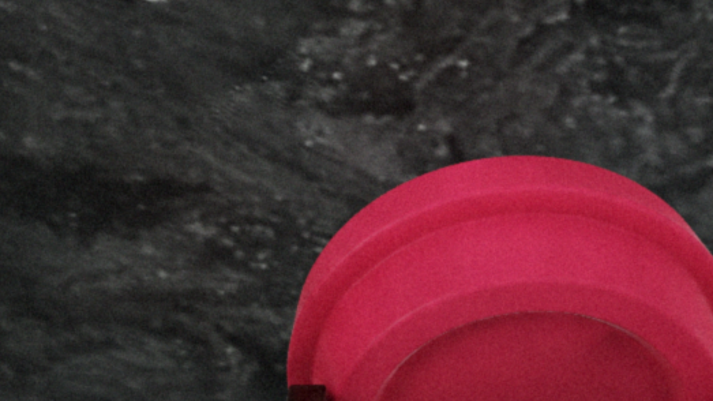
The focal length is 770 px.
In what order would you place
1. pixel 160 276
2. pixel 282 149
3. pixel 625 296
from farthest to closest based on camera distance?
pixel 160 276, pixel 282 149, pixel 625 296

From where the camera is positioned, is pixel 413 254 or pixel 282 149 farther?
pixel 282 149

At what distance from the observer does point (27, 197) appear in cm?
23.7

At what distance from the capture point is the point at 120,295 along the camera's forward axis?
256mm

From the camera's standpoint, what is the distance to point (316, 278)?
154mm

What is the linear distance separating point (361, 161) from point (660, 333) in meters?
0.11

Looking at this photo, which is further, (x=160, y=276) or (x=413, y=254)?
(x=160, y=276)

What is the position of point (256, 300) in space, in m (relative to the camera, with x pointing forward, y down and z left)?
(0.257, 0.033, 0.033)

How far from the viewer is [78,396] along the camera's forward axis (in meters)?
0.28

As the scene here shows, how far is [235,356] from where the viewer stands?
0.884 feet

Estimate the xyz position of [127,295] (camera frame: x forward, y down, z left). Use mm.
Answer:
(256, 31, 76)

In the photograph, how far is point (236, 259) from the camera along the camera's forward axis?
0.25 meters

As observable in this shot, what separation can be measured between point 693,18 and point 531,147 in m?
0.06

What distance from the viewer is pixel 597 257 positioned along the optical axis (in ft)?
0.45

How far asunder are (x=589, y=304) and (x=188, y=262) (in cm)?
14.9

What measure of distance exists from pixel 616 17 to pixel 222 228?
130 mm

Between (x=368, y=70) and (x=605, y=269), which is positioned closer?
(x=605, y=269)

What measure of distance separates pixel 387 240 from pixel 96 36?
0.372 ft

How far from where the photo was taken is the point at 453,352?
0.14 meters

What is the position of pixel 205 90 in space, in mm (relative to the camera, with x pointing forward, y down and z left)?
(218, -31, 43)

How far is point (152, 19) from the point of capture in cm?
20.8

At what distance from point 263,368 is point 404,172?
0.302 ft

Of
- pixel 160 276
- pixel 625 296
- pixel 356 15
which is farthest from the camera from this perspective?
pixel 160 276
